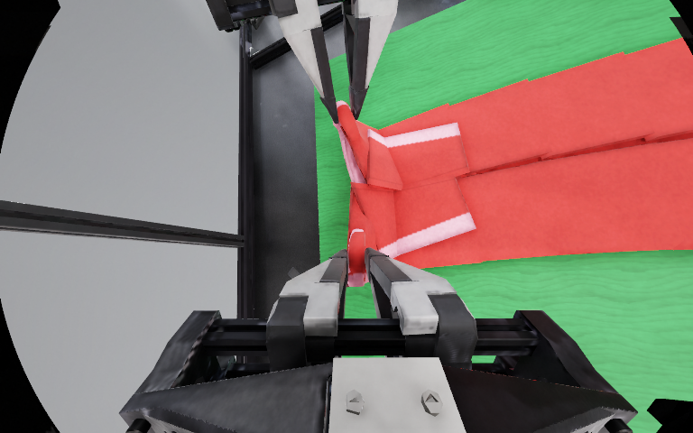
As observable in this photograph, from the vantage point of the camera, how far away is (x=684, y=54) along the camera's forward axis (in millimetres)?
168

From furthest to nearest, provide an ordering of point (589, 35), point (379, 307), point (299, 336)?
1. point (589, 35)
2. point (379, 307)
3. point (299, 336)

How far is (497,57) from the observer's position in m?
0.229

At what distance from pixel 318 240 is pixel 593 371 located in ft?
0.990

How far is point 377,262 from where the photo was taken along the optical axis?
12.6 cm

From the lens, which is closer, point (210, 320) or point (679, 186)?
point (210, 320)

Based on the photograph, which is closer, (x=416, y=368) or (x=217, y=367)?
(x=416, y=368)

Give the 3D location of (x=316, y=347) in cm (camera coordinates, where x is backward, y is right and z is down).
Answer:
(-8.2, -1.2, 5.1)

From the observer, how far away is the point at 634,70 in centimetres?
17.7

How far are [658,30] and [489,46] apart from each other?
12.6 cm

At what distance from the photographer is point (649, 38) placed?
0.185 meters

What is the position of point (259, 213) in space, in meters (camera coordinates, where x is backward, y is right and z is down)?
(-0.400, -0.165, -0.006)

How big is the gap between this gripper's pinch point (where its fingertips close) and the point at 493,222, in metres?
0.129

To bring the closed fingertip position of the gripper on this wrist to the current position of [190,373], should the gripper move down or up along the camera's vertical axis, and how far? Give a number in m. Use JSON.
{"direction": "down", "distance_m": 0.028}

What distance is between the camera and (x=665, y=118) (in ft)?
0.539

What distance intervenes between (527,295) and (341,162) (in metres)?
0.230

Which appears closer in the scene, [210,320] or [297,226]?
[210,320]

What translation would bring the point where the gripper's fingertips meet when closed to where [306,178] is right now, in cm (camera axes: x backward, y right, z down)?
(-20.7, -8.0, -9.7)

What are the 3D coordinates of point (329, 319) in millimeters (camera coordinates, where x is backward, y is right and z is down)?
(-77, -6, 38)

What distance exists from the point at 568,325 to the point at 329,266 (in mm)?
200

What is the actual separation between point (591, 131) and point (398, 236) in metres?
0.184

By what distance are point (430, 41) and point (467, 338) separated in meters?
0.324

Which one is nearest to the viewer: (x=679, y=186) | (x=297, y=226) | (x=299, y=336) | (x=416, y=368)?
(x=416, y=368)

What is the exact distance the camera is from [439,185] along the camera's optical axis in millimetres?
209

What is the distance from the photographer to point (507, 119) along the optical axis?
0.671ft

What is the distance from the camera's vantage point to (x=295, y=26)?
131mm

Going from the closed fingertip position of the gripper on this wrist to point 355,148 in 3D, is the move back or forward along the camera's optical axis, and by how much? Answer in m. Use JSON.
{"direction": "forward", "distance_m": 0.035}
